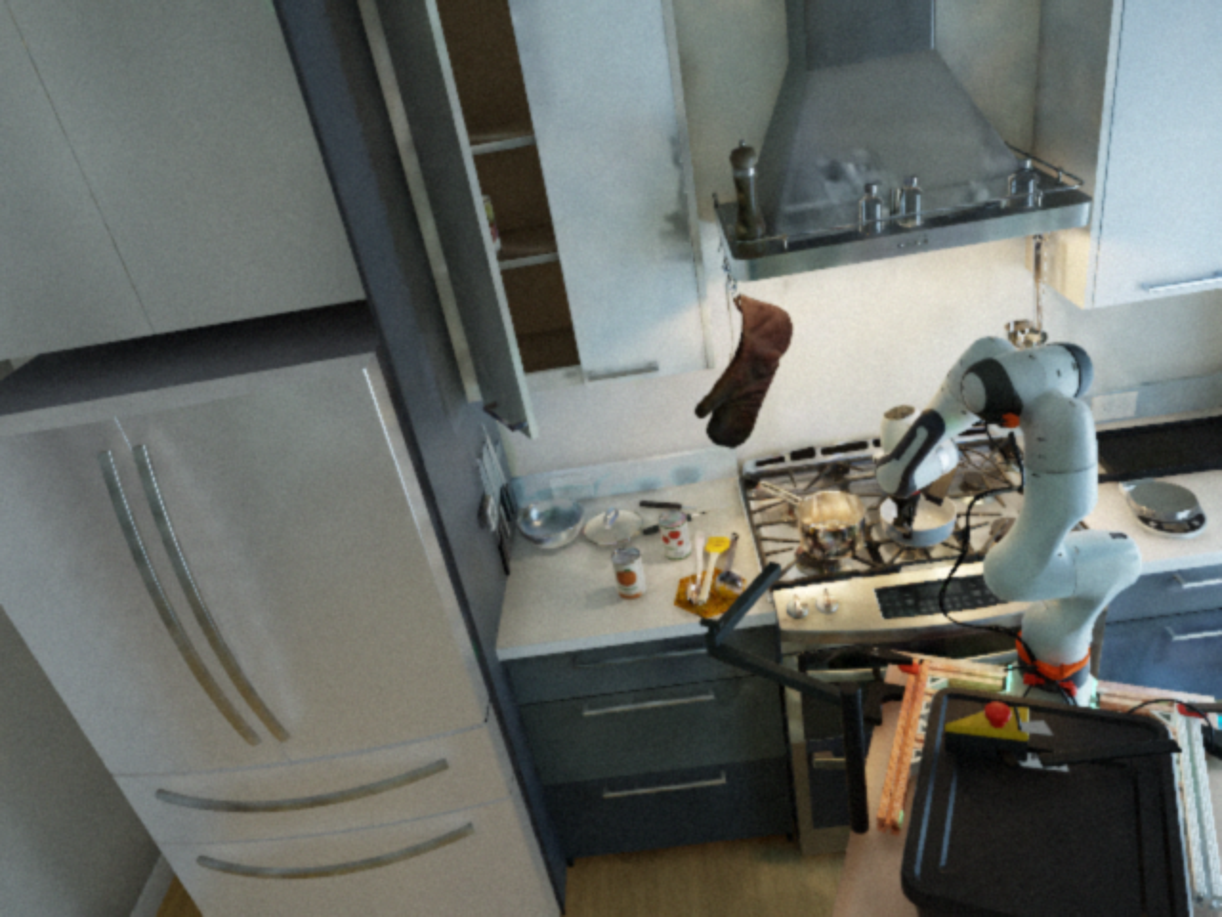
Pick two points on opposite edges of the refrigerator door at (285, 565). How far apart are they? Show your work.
Physical size ~ 47.2 cm
Opposite edges: (187, 599), (429, 518)
Size in pixels = sqrt((429 - 187)**2 + (599 - 518)**2) = 255 px
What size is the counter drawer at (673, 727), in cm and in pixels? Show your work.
Physical size ~ 66.1 cm
Opposite edges: (531, 745), (780, 714)
Size in pixels = sqrt((780 - 531)**2 + (745 - 714)**2) = 251 px
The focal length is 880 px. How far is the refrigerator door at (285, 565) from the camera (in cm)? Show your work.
Depth = focal length * physical size / size in pixels = 880 * 47.2 / 255 = 162.9 cm
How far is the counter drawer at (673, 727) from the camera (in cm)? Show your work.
Depth = focal length * physical size / size in pixels = 880 * 66.1 / 251 = 231.7 cm
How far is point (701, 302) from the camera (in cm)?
206.2
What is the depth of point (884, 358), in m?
2.490
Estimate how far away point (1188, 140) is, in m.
1.892
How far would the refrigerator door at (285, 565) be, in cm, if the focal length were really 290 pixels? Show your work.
Depth = focal length * physical size / size in pixels = 290 * 47.2 / 255 = 53.7 cm
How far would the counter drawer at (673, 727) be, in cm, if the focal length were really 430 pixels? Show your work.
Depth = focal length * physical size / size in pixels = 430 * 66.1 / 251 = 113.2 cm
